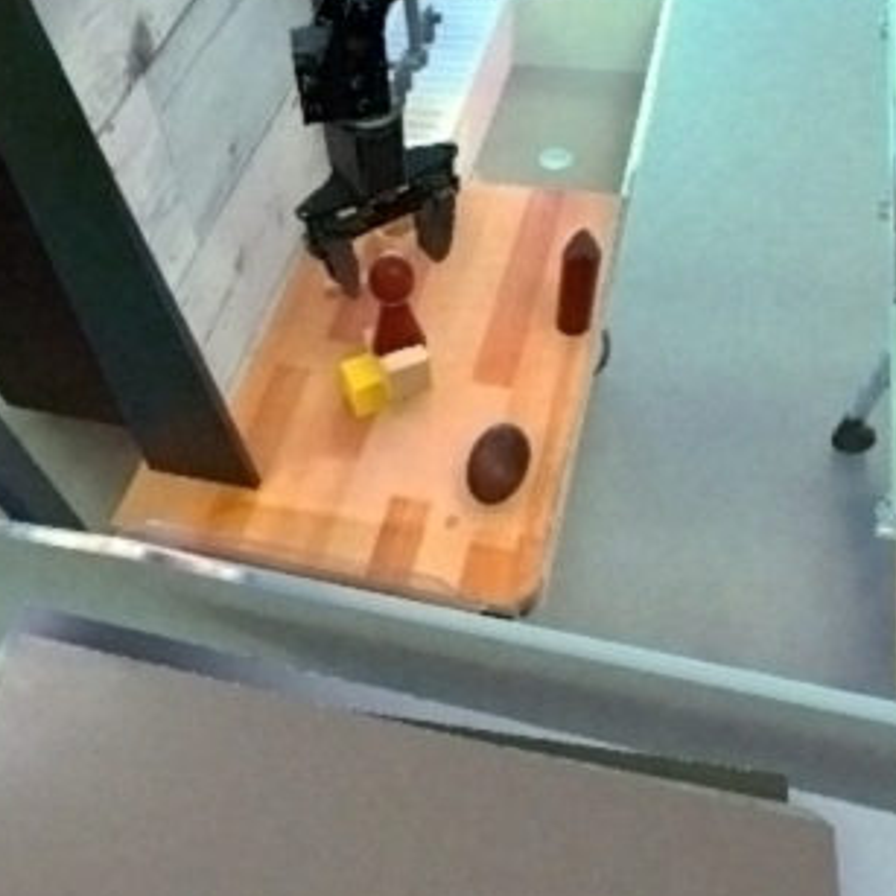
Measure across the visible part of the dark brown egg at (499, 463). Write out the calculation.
Real size ≈ 5.3 cm
Opposite edges: (499, 423), (499, 504)
Size in pixels = 504 - 423 = 81 px
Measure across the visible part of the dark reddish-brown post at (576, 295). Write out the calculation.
Real size ≈ 7.7 cm
Opposite edges: (572, 335), (584, 227)
Size in pixels = √((584 - 572)² + (335 - 227)²) = 109 px
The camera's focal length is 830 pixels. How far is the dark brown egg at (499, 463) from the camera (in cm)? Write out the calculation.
Depth = focal length × real size / size in pixels = 830 × 5.3 / 81 = 54.3 cm
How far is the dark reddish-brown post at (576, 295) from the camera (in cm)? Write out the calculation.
Depth = focal length × real size / size in pixels = 830 × 7.7 / 109 = 58.6 cm
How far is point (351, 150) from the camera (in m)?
0.44
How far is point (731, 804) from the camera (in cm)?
27.1
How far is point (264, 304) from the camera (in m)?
0.64
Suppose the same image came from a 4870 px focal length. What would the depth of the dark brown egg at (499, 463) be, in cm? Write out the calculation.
Depth = focal length × real size / size in pixels = 4870 × 5.3 / 81 = 318.7 cm
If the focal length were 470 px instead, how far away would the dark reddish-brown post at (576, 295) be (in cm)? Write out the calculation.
Depth = focal length × real size / size in pixels = 470 × 7.7 / 109 = 33.2 cm
